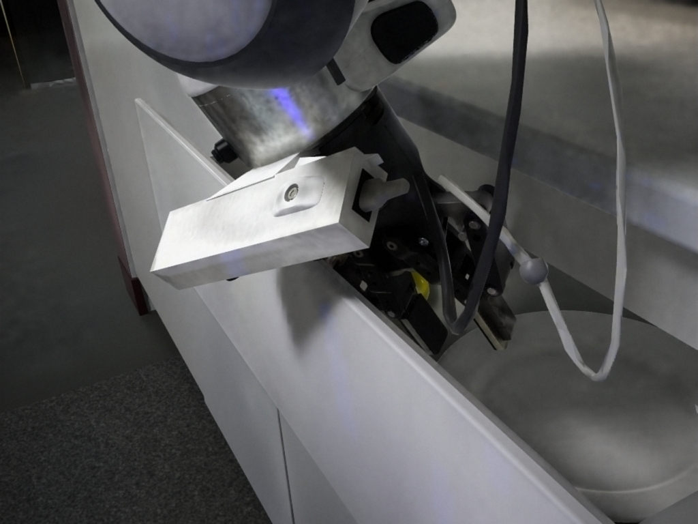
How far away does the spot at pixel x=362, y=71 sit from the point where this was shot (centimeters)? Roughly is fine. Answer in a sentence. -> The spot at pixel x=362, y=71 lies at roughly 34 cm from the camera.
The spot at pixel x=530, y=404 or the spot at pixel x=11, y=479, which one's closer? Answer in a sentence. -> Between the spot at pixel x=11, y=479 and the spot at pixel x=530, y=404, the lens is nearest to the spot at pixel x=530, y=404.
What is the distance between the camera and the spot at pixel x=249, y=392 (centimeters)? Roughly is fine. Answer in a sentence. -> Measured from the camera, the spot at pixel x=249, y=392 is 103 cm away.
